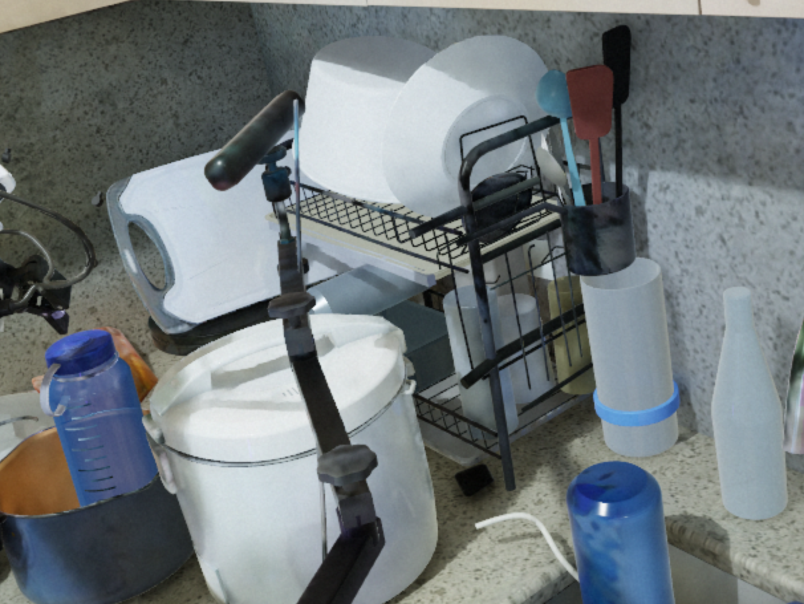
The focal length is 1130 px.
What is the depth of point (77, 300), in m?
1.782
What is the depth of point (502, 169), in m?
1.328
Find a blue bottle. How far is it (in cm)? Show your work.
Location: (629, 550)
Opposite edges: (582, 597), (672, 584)
Span in the image = √((672 − 582)² + (597 − 584)²) = 91 px
True span ≈ 8.9 cm
Distance from the camera = focal length × true span / span in the image = 1130 × 8.9 / 91 = 110.5 cm
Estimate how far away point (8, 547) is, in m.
1.243
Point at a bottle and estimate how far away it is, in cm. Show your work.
Location: (752, 450)
Opposite edges: (711, 406), (779, 401)
Span in the image = √((779 − 711)² + (406 − 401)²) = 68 px
True span ≈ 6.9 cm
Distance from the camera = focal length × true span / span in the image = 1130 × 6.9 / 68 = 114.7 cm
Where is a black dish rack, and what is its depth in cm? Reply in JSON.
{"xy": [442, 424], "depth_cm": 144.2}
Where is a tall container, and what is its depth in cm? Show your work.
Location: (637, 347)
Opposite edges: (593, 364), (669, 353)
Span in the image = √((669 − 593)² + (364 − 353)²) = 77 px
True span ≈ 9.0 cm
Distance from the camera = focal length × true span / span in the image = 1130 × 9.0 / 77 = 132.1 cm
